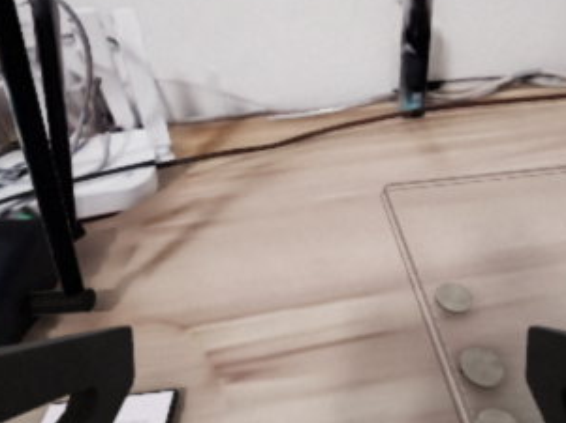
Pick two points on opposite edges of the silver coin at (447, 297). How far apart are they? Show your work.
True size ~ 2.5 cm
Edges: (434, 297), (471, 297)
Apparent size = 471 - 434 = 37 px
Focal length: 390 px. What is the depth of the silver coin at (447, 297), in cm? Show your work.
Depth = focal length * true size / apparent size = 390 * 2.5 / 37 = 26.4 cm
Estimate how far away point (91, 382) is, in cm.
7.7
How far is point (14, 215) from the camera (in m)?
0.335
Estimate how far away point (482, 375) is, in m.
0.224
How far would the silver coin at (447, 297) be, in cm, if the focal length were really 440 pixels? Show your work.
Depth = focal length * true size / apparent size = 440 * 2.5 / 37 = 29.7 cm
